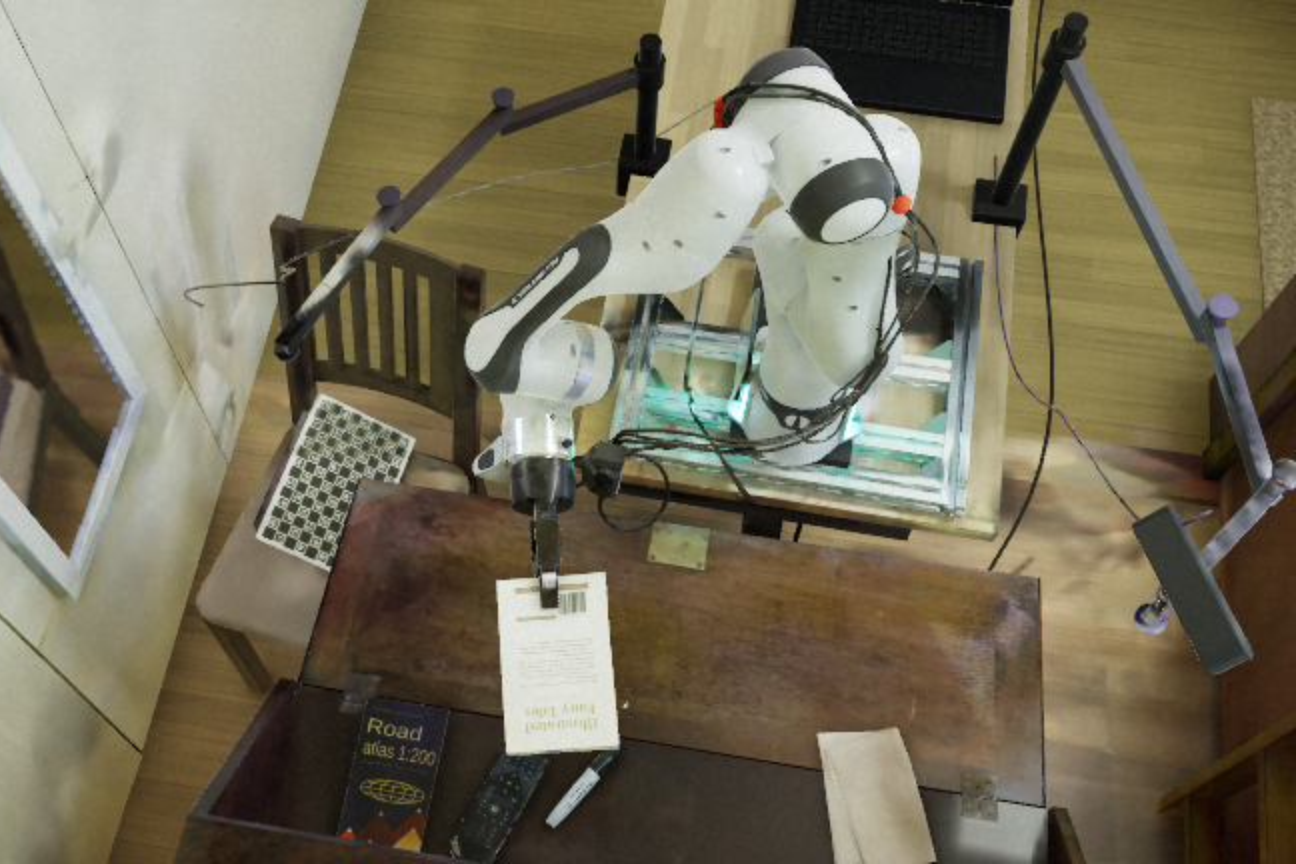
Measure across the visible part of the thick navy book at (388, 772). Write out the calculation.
Actual size ≈ 10.6 cm
Endpoints: (352, 764), (433, 782)
Size in pixels = √((433 − 352)² + (782 − 764)²) = 83 px
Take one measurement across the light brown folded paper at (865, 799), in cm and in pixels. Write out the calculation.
Actual size ≈ 11.2 cm
Endpoints: (828, 805), (917, 793)
Size in pixels = √((917 − 828)² + (805 − 793)²) = 90 px
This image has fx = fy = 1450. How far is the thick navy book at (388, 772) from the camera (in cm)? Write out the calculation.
Distance from the camera = focal length × actual size / size in pixels = 1450 × 10.6 / 83 = 185.2 cm
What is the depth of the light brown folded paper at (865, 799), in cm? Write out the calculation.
Distance from the camera = focal length × actual size / size in pixels = 1450 × 11.2 / 90 = 180.4 cm
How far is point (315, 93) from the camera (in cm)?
320.3
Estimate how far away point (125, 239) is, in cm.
228.2
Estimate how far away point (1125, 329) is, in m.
3.048
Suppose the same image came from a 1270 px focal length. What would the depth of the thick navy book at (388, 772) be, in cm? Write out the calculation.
Distance from the camera = focal length × actual size / size in pixels = 1270 × 10.6 / 83 = 162.2 cm
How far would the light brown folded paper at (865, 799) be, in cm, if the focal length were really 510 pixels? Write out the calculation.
Distance from the camera = focal length × actual size / size in pixels = 510 × 11.2 / 90 = 63.5 cm
